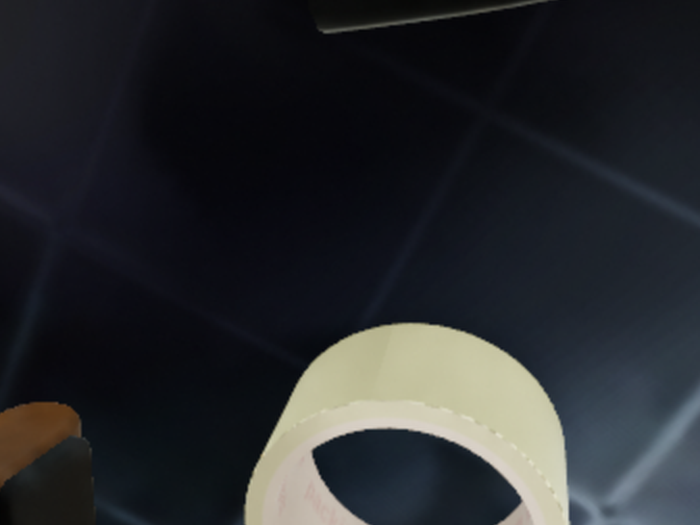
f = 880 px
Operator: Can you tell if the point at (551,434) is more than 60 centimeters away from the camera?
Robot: no
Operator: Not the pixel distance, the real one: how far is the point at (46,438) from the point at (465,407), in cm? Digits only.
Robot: 12.1
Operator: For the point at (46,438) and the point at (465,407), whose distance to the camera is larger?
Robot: point at (465,407)
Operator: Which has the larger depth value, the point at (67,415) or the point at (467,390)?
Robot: point at (467,390)
